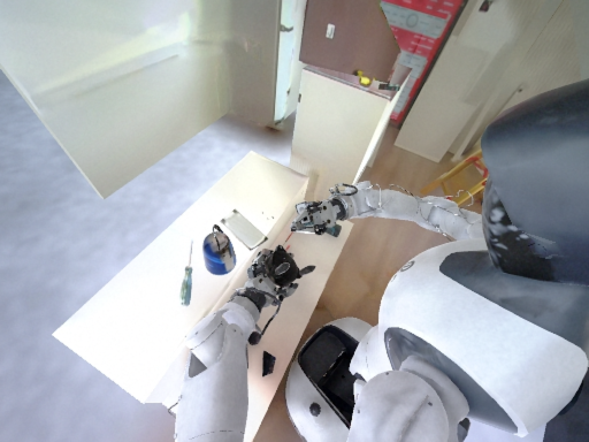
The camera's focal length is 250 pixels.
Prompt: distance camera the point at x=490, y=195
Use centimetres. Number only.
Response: 29.4

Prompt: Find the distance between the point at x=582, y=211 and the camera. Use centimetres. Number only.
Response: 22.7

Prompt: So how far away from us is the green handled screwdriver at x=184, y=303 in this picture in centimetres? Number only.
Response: 66.6

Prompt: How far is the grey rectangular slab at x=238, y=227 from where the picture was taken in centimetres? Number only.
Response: 85.2

